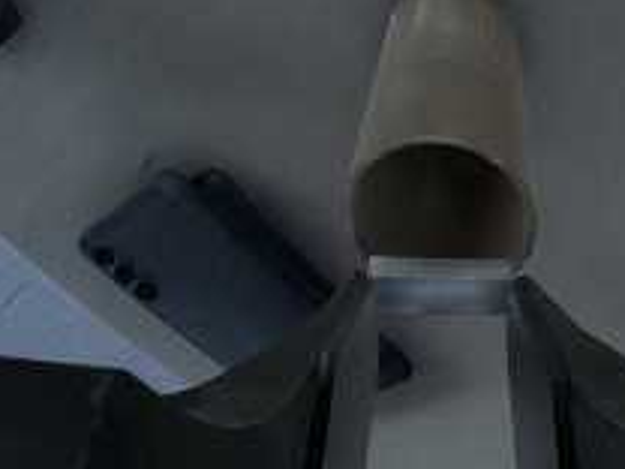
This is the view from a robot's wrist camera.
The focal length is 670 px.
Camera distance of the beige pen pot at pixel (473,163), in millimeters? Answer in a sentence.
In this image, the depth of the beige pen pot at pixel (473,163) is roughly 215 mm.
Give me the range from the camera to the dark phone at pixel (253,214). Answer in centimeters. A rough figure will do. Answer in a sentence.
The z-distance from the camera to the dark phone at pixel (253,214) is 30 cm.
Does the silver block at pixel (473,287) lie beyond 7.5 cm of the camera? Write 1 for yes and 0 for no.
1
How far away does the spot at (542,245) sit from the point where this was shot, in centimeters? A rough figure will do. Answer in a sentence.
The distance from the camera to the spot at (542,245) is 29 cm.
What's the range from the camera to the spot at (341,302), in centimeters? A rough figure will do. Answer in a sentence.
The distance from the camera to the spot at (341,302) is 12 cm.
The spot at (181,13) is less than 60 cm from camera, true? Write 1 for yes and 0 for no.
1
